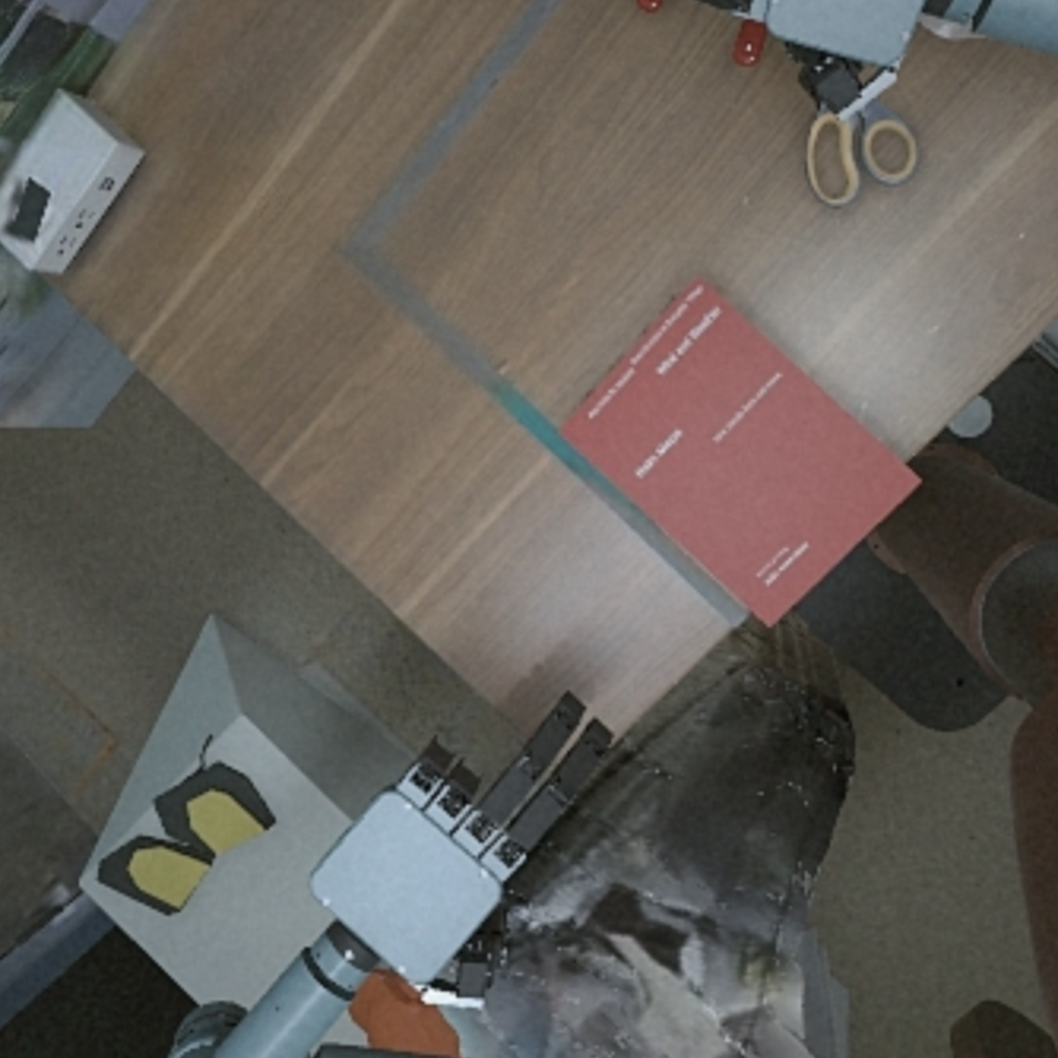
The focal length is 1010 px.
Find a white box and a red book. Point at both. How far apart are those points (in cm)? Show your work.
White box: at (58, 147), depth ≈ 85.7 cm
Red book: at (796, 489), depth ≈ 80.1 cm
Difference in the image plane ≈ 68.0 cm
Depth difference = 85.7 - 80.1 = 5.6 cm
Total distance = √(difference in the image plane² + depth difference²) = √(68.0² + 5.6²) = 68.2 cm
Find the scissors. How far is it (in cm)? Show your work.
Pixel: (879, 118)
Edge pixels: (804, 159), (918, 145)
Apparent size = √((918 - 804)² + (159 - 145)²) = 115 px
Real size ≈ 8.4 cm
Depth = focal length × real size / apparent size = 1010 × 8.4 / 115 = 73.8 cm
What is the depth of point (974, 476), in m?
1.137
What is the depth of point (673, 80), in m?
0.799
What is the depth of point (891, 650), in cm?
143.2
